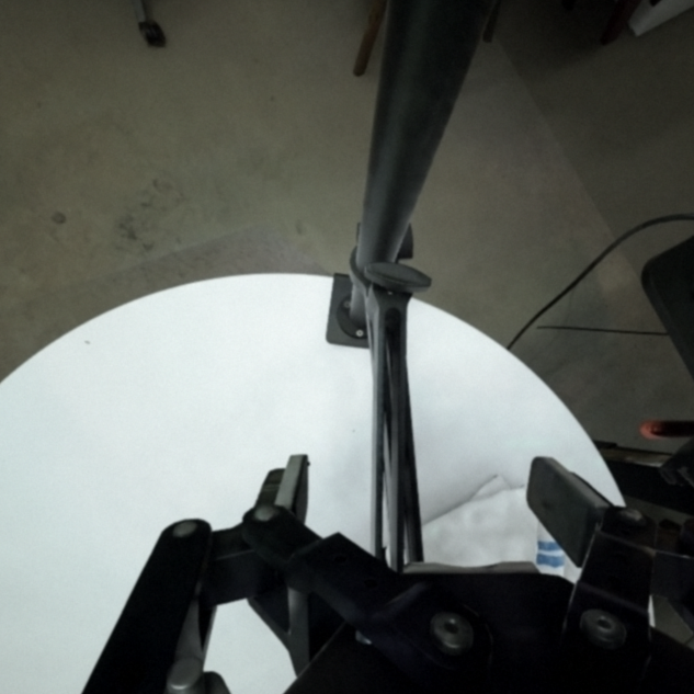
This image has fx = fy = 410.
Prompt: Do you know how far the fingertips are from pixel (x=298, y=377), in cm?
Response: 33.5

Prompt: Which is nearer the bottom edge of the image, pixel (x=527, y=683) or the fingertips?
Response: pixel (x=527, y=683)

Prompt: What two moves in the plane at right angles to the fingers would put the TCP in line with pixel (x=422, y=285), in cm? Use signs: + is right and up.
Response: 1.7, 6.9

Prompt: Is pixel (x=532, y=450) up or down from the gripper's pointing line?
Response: down

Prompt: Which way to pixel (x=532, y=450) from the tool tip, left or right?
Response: right

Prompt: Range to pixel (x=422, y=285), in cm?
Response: 22.9

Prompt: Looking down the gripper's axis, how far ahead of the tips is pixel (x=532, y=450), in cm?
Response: 29.6

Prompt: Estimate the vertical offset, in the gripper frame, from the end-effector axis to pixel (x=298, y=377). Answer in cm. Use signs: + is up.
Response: -4.4

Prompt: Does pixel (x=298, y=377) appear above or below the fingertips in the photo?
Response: above

